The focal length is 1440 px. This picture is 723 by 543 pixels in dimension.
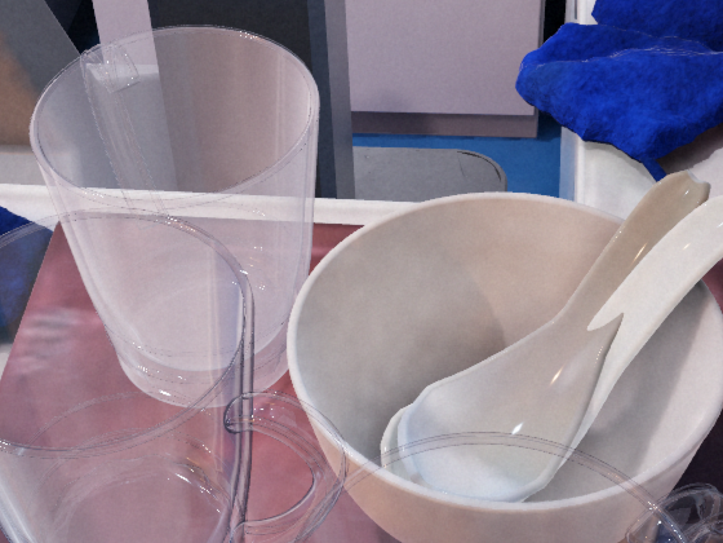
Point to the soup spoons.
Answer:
[621, 282]

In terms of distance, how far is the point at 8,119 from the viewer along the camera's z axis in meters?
1.072

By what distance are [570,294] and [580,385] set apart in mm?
38

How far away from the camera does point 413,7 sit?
169.6 cm

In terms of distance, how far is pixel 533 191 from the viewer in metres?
1.767

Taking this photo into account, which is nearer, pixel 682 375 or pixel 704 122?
pixel 682 375

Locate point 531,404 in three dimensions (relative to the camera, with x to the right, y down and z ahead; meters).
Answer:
(0.047, 0.037, 0.409)

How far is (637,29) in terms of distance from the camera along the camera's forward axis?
606 millimetres

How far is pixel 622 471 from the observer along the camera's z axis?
0.412m

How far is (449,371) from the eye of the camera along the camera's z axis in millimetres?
440

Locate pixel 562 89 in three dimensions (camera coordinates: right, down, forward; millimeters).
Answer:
(77, -70, 571)

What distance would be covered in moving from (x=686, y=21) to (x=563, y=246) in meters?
0.212

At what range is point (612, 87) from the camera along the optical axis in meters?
0.571

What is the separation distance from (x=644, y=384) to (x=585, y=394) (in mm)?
27

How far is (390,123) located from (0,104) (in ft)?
2.762

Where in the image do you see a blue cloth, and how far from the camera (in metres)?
[696, 44], 0.587 metres

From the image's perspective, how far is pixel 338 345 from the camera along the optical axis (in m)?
0.415

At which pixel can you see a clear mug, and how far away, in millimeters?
[110, 372], 408 millimeters

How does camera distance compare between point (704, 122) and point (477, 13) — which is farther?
point (477, 13)
